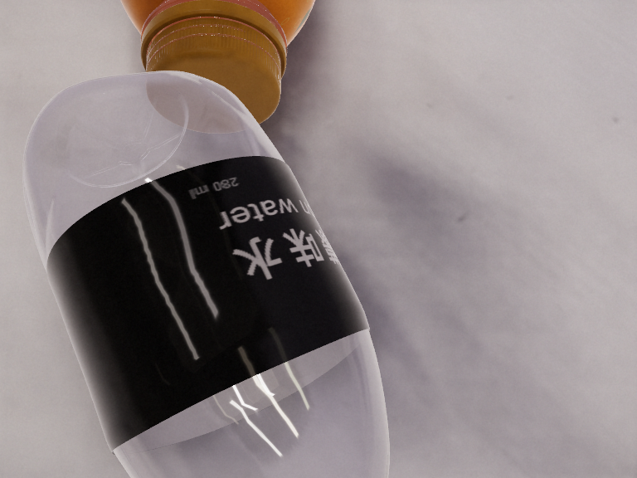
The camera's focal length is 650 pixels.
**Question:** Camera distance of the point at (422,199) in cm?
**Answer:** 20.5

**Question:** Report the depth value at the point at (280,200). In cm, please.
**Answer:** 13.4

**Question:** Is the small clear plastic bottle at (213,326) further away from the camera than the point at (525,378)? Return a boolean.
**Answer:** false

